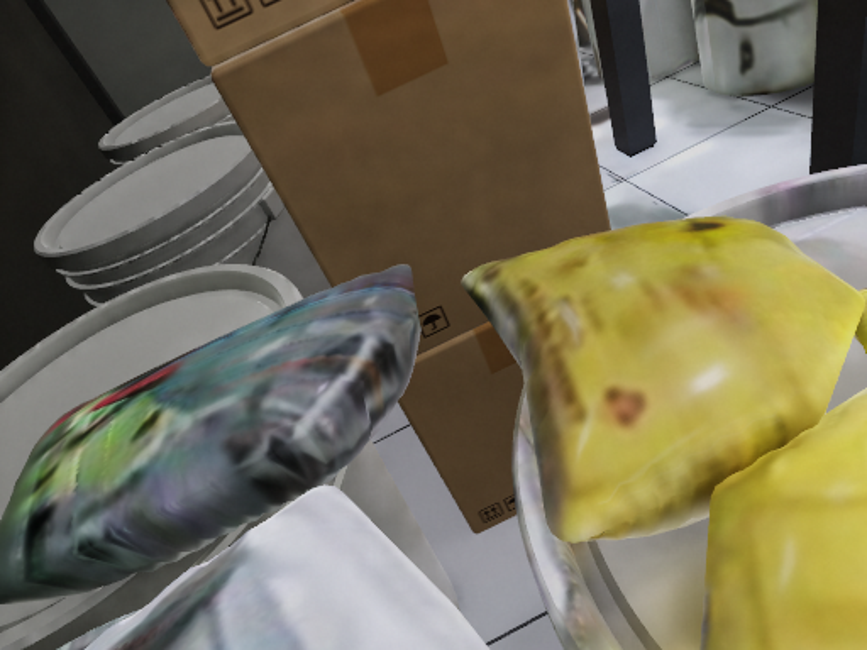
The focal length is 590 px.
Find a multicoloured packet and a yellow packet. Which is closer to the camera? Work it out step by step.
Multicoloured packet: pixel (127, 442), depth ≈ 24.0 cm
Yellow packet: pixel (698, 391), depth ≈ 16.4 cm
Depths: 16.4 < 24.0
Closer to the camera: yellow packet
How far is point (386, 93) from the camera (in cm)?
35.9
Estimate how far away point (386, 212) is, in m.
0.400
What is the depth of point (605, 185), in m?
1.064
